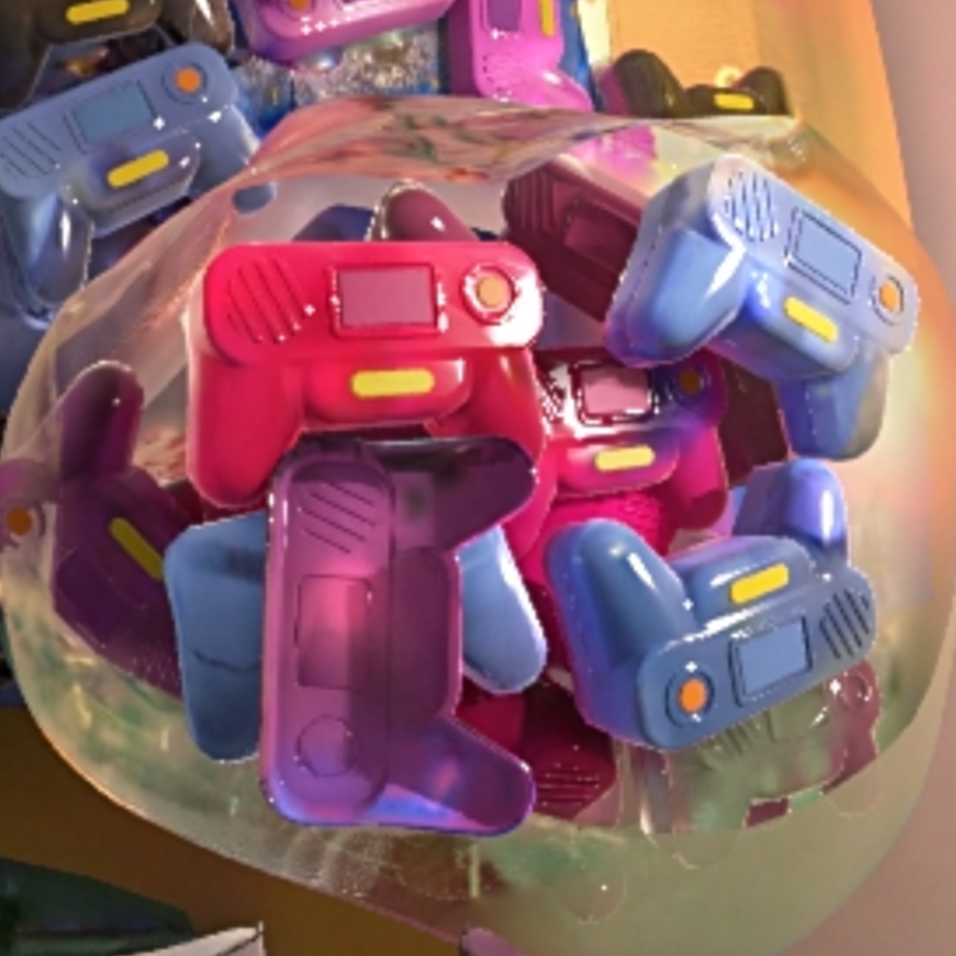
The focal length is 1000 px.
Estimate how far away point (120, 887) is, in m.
0.829
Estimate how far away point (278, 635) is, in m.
0.294
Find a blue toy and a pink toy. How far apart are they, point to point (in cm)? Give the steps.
Blue toy: at (723, 639), depth: about 30.1 cm
Pink toy: at (292, 334), depth: about 28.4 cm
Gap across the image: about 16.3 cm
Depth gap = 30.1 - 28.4 = 1.7 cm
Distance = sqrt(gap across the image^2 + depth gap^2) = sqrt(16.3^2 + 1.7^2) = 16.4 cm
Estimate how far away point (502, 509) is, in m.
0.298
